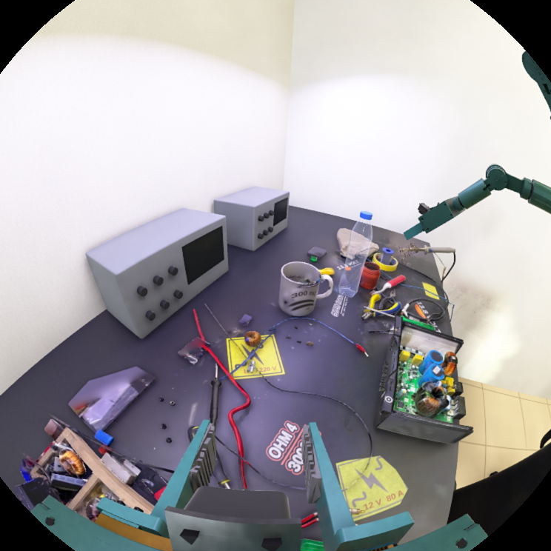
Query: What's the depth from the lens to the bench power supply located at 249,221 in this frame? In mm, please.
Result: 691
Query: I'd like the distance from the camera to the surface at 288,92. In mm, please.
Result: 886
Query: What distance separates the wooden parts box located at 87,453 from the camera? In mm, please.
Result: 170
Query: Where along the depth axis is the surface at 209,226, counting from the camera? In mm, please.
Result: 509
